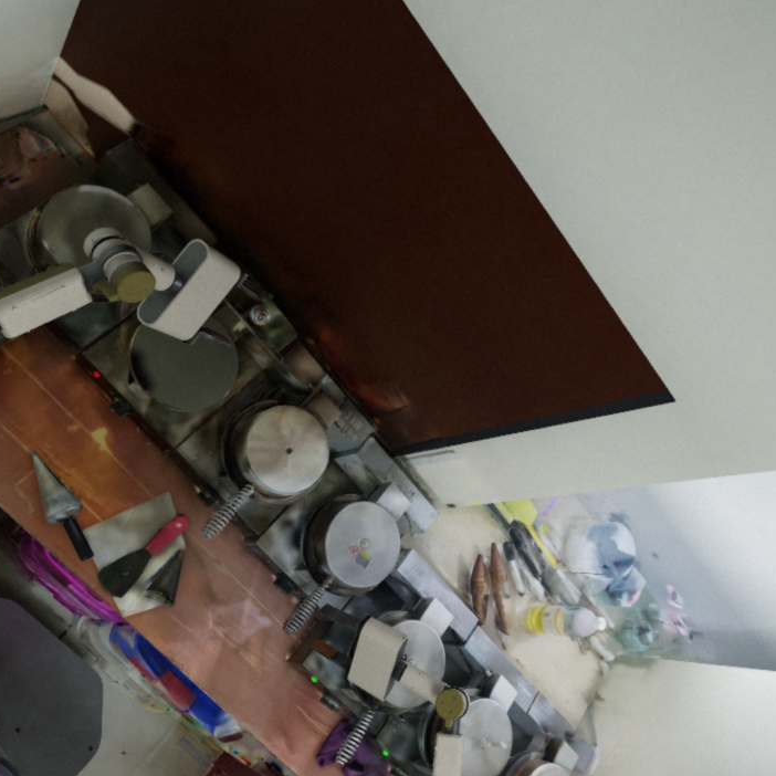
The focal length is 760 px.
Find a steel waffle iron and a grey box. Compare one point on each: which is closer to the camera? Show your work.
Steel waffle iron: pixel (363, 515), depth ~ 158.0 cm
Grey box: pixel (564, 589), depth ~ 204.0 cm
Compare the depths: 158.0 < 204.0
Closer: steel waffle iron
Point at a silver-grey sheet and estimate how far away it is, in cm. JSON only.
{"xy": [143, 517], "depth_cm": 156.3}
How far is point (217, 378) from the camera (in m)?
1.532
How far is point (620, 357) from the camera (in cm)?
118.0
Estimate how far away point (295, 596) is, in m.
1.701
